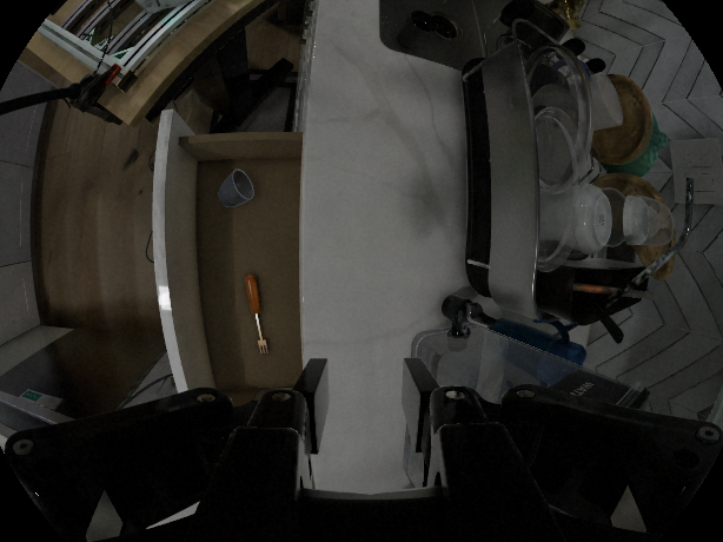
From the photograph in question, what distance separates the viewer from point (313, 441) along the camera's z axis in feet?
0.226

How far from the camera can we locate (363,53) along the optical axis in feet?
0.878

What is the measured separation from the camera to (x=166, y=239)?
0.969 ft

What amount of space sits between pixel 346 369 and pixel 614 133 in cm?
52.3

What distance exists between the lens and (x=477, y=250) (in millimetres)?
340

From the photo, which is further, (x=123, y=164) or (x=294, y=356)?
(x=123, y=164)

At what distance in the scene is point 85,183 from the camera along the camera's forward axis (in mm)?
812

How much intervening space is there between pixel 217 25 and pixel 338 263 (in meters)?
0.553

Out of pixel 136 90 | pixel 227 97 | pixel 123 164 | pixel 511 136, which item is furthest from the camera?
pixel 123 164

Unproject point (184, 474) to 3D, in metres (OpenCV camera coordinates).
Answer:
(-0.046, 0.053, 0.048)

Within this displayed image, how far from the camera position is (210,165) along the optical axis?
412 millimetres

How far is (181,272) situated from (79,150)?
134.5cm

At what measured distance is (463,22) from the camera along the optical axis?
54.0 cm

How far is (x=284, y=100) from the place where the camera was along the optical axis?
1.046 metres

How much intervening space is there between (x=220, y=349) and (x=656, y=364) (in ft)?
2.885

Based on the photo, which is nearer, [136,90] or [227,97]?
[136,90]

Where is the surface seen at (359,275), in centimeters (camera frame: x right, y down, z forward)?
(-0.2, 0.5, 30.8)

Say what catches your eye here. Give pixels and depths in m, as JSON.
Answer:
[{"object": "dish rack", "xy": [492, 145], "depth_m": 0.254}, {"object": "round brown wooden dish", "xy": [627, 136], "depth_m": 0.235}]
